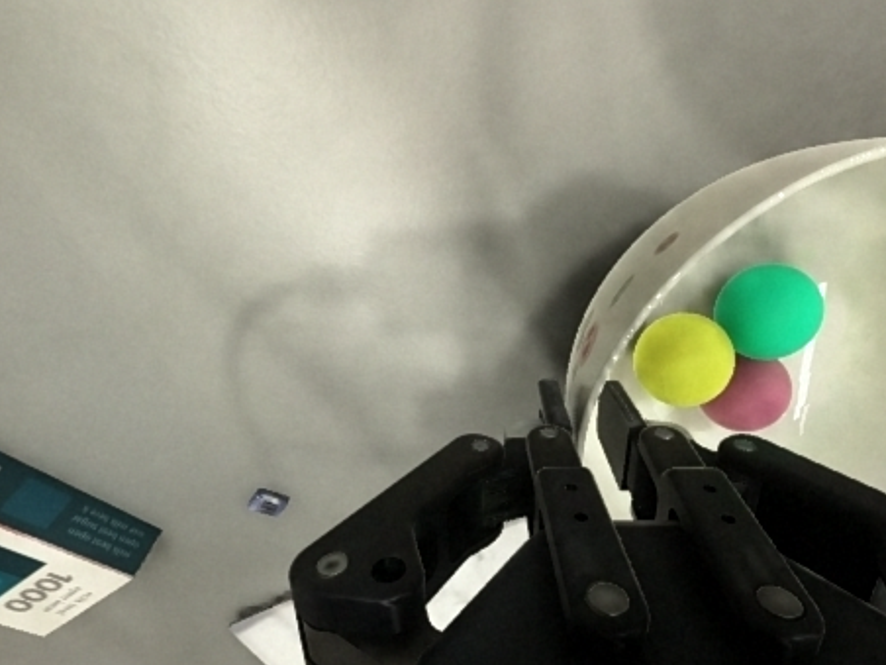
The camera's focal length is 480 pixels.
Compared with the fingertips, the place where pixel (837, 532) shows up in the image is lower.
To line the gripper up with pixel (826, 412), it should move 135 mm to the right and 32 mm down.
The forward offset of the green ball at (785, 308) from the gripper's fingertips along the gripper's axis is 22 mm.
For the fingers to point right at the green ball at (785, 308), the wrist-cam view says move up.
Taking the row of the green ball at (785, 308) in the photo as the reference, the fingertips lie below it.
